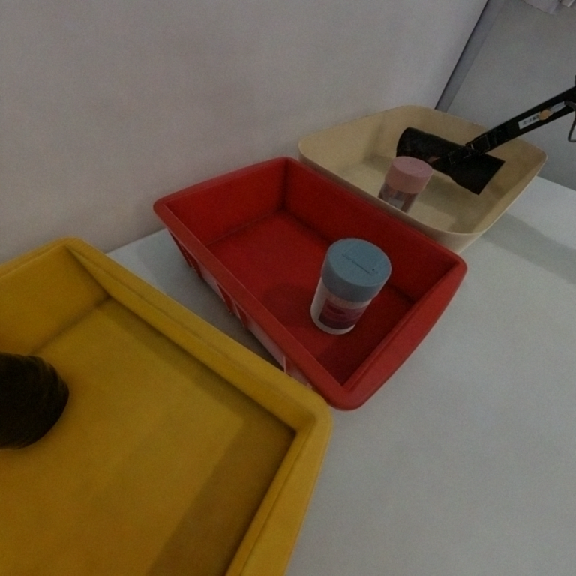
pixel x=187, y=456 camera distance (cm): 16.2
real distance the jar at x=337, y=320 to the pink cap at x=397, y=175 (cm): 19.6
farther from camera (pixel x=37, y=31 vs the pink cap at x=397, y=175): pink cap at x=397, y=175
